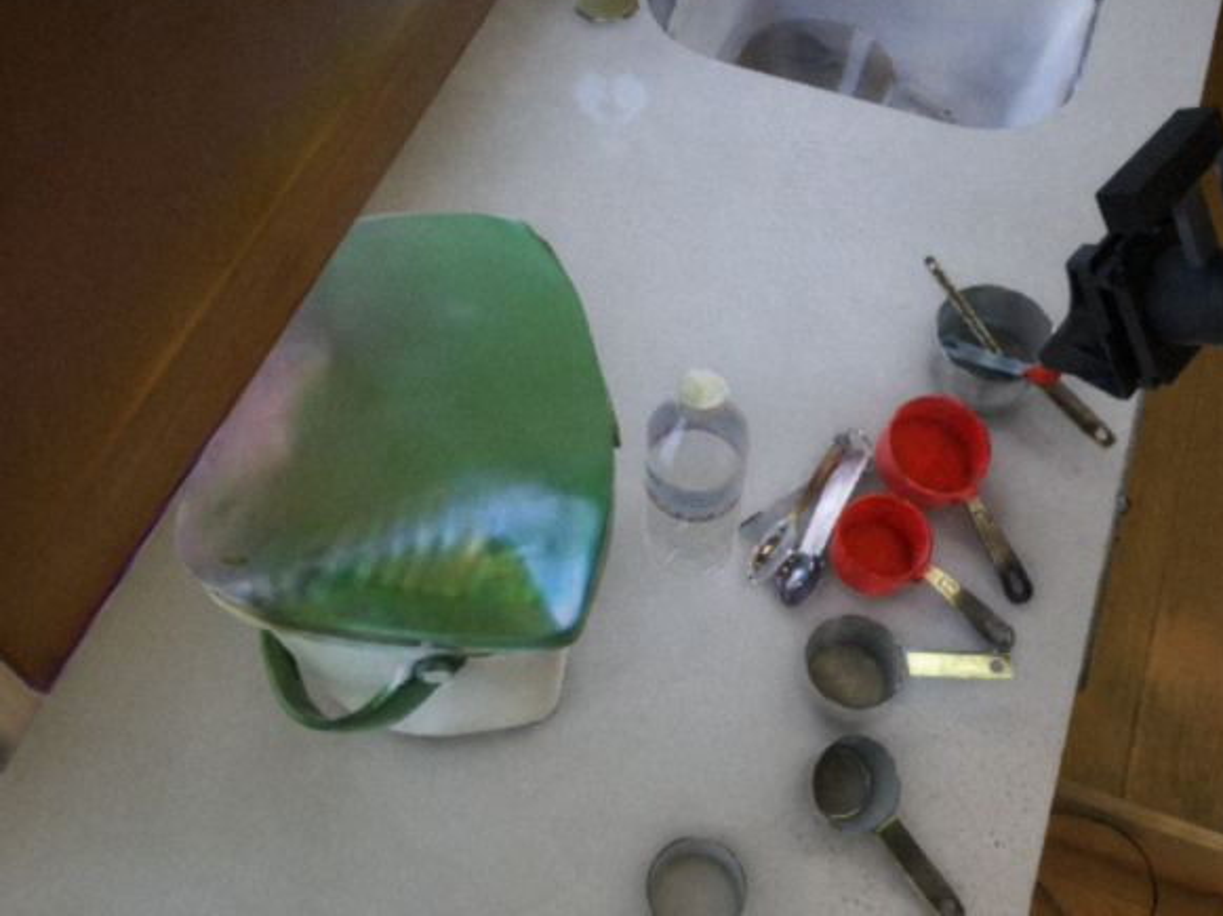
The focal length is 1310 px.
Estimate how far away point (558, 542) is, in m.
0.64
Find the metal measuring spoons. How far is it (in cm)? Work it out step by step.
Pixel: (786, 569)
Edges: (753, 582), (875, 460)
Apparent span = √((875 − 753)² + (582 − 460)²) = 173 px
Physical span ≈ 12.1 cm
Depth = focal length × physical span / apparent span = 1310 × 12.1 / 173 = 91.6 cm
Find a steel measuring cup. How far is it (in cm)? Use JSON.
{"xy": [840, 786], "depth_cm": 79.1}
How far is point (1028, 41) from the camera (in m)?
1.36
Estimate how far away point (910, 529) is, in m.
0.88
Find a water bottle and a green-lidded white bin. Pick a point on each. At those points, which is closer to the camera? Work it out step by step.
Water bottle: at (691, 479), depth ≈ 74.2 cm
Green-lidded white bin: at (373, 565), depth ≈ 61.8 cm
Compare the depths: 61.8 < 74.2
Closer to the camera: green-lidded white bin
